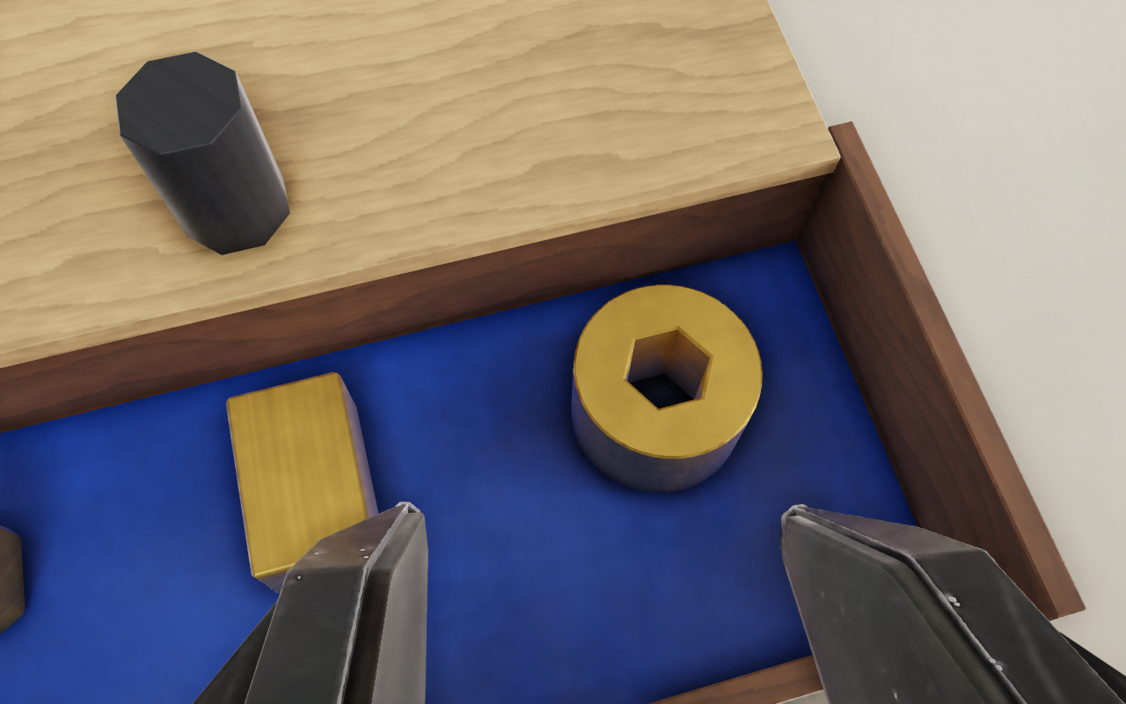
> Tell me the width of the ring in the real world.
25 millimeters
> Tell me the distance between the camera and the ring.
130 millimeters
